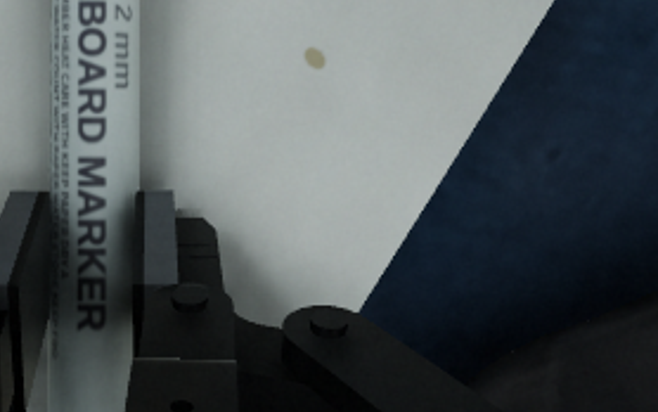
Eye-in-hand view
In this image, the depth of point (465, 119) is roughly eighteen centimetres.
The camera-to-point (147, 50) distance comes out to nineteen centimetres.
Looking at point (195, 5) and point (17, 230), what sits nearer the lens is point (17, 230).
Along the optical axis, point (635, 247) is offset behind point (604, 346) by three centimetres.
